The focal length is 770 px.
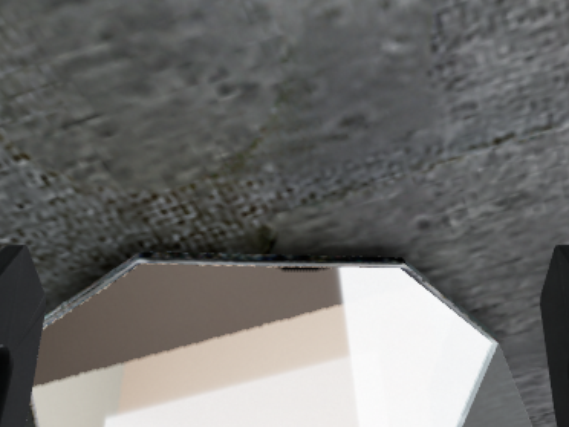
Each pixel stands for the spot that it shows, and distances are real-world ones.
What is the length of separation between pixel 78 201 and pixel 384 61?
0.267ft

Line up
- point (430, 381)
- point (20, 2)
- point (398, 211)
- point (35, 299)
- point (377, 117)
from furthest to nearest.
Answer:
point (430, 381) → point (398, 211) → point (377, 117) → point (20, 2) → point (35, 299)

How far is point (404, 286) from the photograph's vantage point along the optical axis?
0.693 feet

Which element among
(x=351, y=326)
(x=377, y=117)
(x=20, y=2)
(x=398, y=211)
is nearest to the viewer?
(x=20, y=2)

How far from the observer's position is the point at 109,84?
16.7 cm

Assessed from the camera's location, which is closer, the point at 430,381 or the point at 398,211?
the point at 398,211

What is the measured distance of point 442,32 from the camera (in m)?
0.161

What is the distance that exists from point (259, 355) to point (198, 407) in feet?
0.105

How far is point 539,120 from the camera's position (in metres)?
0.177

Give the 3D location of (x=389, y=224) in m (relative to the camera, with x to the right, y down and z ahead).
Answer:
(0.027, 0.003, 0.199)

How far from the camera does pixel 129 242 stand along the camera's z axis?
0.659 feet

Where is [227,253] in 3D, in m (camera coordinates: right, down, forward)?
(-0.015, 0.010, 0.205)

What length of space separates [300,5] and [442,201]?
0.066 meters

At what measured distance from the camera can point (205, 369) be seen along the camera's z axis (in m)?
0.233

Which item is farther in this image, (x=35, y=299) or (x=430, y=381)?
(x=430, y=381)

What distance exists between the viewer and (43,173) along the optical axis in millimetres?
184

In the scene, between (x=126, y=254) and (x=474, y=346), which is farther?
(x=474, y=346)

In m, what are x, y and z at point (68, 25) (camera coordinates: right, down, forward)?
(-0.044, -0.038, 0.157)

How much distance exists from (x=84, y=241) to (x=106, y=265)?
0.010 metres

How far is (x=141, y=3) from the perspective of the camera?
0.506 feet

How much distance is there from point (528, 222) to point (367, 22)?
0.076 meters

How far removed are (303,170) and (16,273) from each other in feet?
0.278

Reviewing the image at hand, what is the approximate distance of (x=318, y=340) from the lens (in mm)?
226
